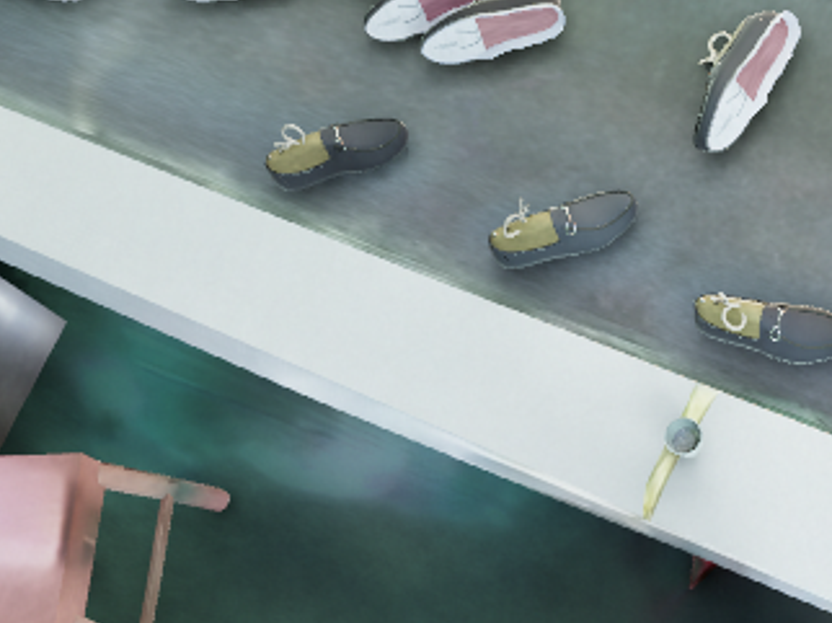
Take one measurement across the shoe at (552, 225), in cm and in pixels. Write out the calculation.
Real size ≈ 23.4 cm
Endpoints: (488, 241), (637, 206)
Apparent size = √((637 - 488)² + (241 - 206)²) = 153 px
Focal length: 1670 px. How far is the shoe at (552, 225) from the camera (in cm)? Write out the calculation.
Distance = focal length × real size / apparent size = 1670 × 23.4 / 153 = 255.4 cm
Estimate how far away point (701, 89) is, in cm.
258.8
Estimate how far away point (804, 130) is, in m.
2.527
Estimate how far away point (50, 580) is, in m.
2.912
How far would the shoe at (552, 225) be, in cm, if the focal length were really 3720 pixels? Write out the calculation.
Distance = focal length × real size / apparent size = 3720 × 23.4 / 153 = 568.9 cm
